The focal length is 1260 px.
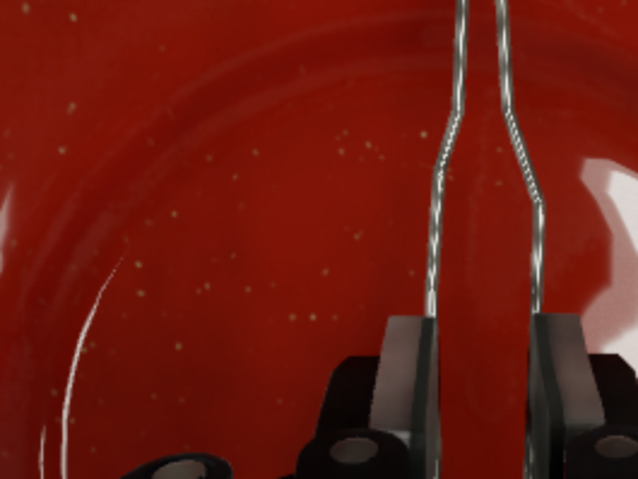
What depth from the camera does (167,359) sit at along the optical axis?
0.27 metres

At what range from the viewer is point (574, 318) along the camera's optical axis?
173 millimetres

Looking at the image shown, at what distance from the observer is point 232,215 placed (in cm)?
26.9

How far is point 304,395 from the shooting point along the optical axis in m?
0.27

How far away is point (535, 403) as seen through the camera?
0.529 ft

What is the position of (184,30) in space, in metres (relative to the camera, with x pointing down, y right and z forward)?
(-0.042, -0.026, 0.256)

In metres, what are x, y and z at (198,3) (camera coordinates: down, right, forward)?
(-0.047, -0.023, 0.254)

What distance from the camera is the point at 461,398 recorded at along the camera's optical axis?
261 mm

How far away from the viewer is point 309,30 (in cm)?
25.5

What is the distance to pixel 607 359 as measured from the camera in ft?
0.56

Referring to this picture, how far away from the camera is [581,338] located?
16.6cm
